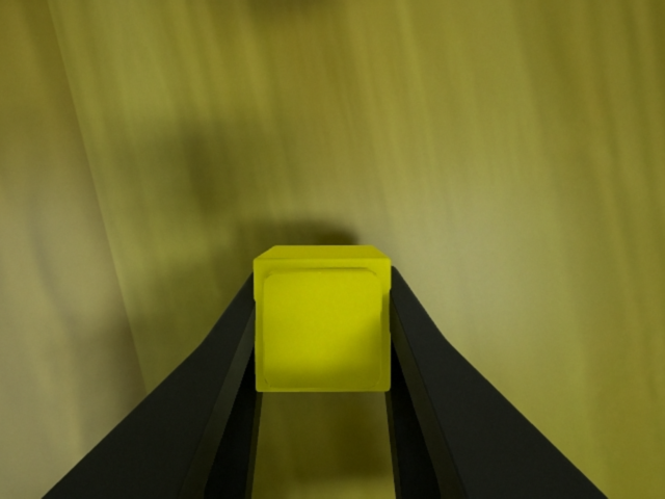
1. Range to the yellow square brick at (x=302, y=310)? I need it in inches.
3.9 inches.
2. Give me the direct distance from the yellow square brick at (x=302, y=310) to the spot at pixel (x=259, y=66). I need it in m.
About 0.094 metres, straight-line.
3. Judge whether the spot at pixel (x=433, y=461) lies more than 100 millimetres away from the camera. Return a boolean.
False
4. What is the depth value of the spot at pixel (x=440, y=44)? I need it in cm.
Depth: 15.1 centimetres.
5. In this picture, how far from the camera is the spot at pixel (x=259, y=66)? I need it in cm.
I'd estimate 15.1 centimetres.
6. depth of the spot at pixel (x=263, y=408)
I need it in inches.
Around 6.3 inches.
